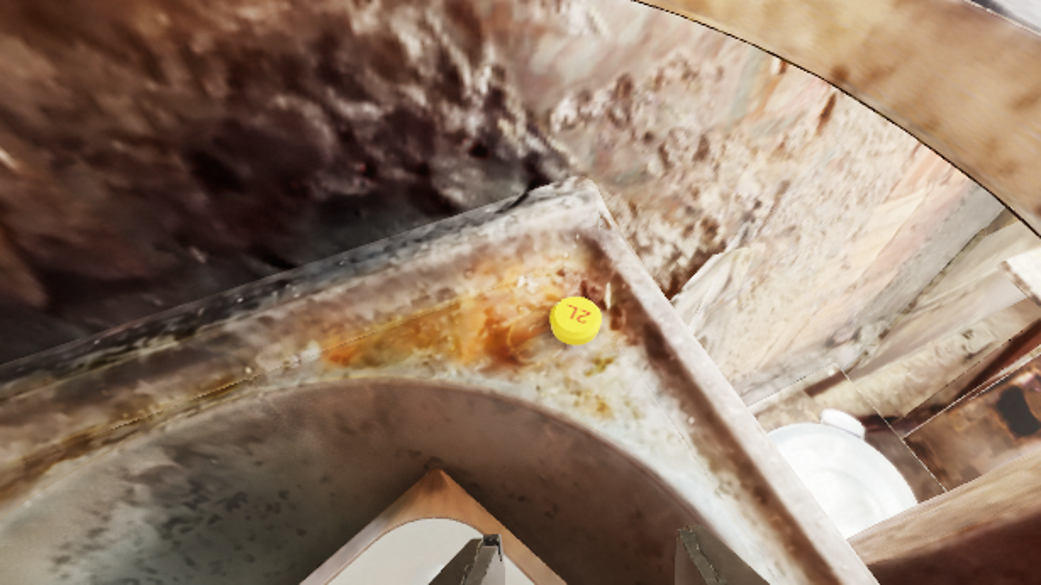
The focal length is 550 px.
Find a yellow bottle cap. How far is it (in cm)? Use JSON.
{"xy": [572, 329], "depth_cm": 32.2}
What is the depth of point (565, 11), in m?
0.272
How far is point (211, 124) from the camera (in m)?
0.237
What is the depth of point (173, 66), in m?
0.215
